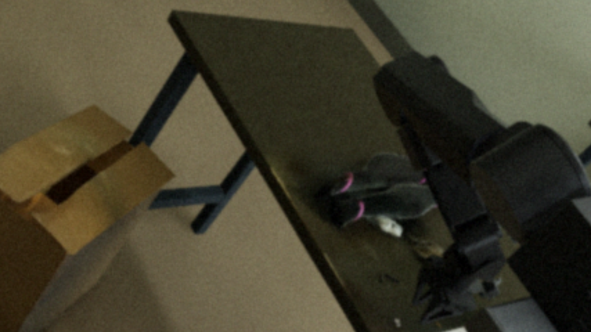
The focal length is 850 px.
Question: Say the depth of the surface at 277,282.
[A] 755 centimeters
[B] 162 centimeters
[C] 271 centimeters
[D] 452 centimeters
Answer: C

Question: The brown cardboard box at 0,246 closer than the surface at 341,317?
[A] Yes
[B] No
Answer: A

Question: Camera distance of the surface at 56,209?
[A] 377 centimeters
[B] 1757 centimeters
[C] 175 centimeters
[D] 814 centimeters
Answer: C

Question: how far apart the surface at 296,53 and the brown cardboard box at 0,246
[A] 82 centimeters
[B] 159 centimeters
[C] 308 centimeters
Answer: A

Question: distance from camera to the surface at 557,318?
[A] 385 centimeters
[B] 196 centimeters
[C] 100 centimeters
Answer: C

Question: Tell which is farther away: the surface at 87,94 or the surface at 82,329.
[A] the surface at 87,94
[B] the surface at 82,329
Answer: A

